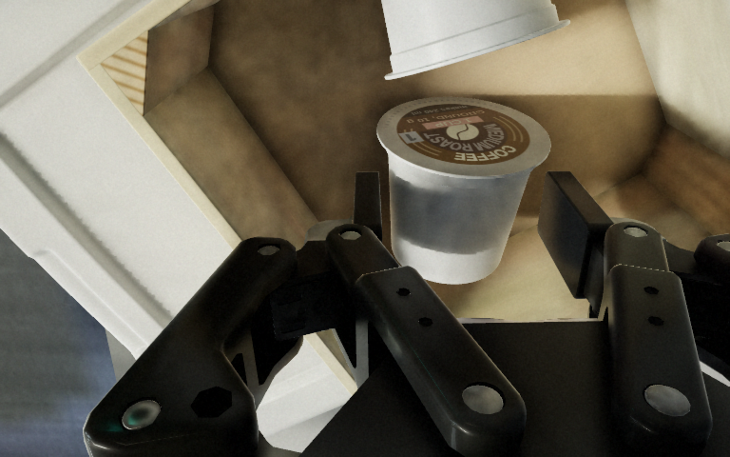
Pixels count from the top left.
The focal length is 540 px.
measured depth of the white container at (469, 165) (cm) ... 14.3
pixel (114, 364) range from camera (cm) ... 39.1
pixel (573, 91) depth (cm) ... 18.0
